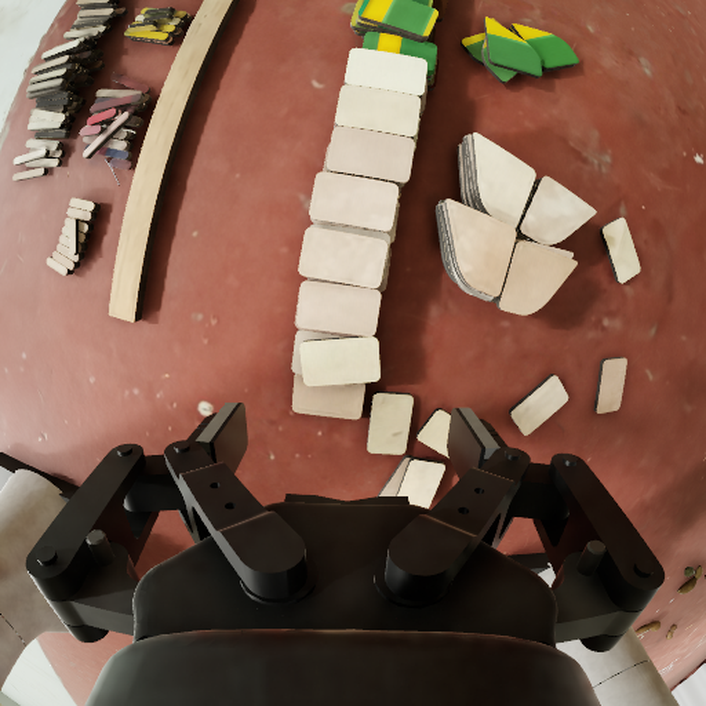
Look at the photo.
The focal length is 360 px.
For this image, determine the depth of the cream wedge @ [492, 188]. [centimeters] Number only.
18.0

How long would a straight line from the point at [177, 490] to the cream wedge @ [492, 188] be (centimeters)? Number only.
20.7

What's the camera's distance to the light wooden strip @ [153, 162] (centimeters)? Number only.
19.8

The point at [177, 490] or the point at [164, 133], which one's closer?
point at [177, 490]

